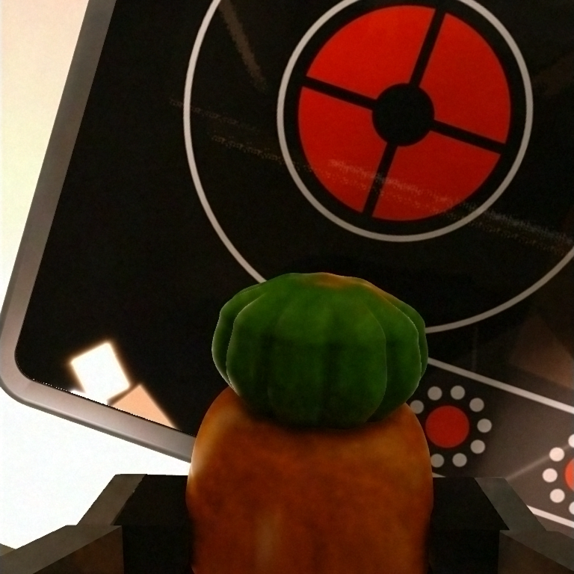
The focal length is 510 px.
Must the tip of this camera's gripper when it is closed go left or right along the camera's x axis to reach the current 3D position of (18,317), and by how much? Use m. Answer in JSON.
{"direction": "left", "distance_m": 0.074}

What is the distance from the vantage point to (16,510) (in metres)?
0.143

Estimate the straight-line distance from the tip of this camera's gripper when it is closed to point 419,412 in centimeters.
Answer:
5.3

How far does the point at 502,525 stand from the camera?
0.068m

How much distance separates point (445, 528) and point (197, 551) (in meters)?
0.033

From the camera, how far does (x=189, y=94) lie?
127mm

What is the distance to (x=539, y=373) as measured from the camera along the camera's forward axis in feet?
0.420

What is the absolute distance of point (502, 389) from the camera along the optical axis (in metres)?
0.129

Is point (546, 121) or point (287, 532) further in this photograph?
point (546, 121)

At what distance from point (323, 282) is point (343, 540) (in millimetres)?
32

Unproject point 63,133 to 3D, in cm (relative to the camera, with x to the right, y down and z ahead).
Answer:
(-5.6, -3.9, 13.0)

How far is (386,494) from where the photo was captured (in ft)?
0.207

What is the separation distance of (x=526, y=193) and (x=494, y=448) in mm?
64

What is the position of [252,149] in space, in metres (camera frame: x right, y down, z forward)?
(-0.008, -0.034, 0.128)

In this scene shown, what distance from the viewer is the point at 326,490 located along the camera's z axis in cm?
6.1

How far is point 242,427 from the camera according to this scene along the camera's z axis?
0.067 meters

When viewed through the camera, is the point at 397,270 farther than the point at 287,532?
Yes

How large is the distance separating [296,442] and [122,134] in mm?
97

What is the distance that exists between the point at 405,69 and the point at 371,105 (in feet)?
0.038

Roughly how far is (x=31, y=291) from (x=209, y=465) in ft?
0.294

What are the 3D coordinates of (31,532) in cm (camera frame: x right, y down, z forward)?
(-7.1, 6.8, 14.3)

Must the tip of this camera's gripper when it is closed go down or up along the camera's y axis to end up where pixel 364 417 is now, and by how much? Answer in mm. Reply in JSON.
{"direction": "up", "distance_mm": 22}

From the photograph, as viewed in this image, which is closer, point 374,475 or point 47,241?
point 374,475

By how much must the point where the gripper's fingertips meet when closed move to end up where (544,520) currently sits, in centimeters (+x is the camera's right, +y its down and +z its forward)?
(6.2, 2.1, 4.3)

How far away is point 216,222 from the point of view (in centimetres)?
13.0
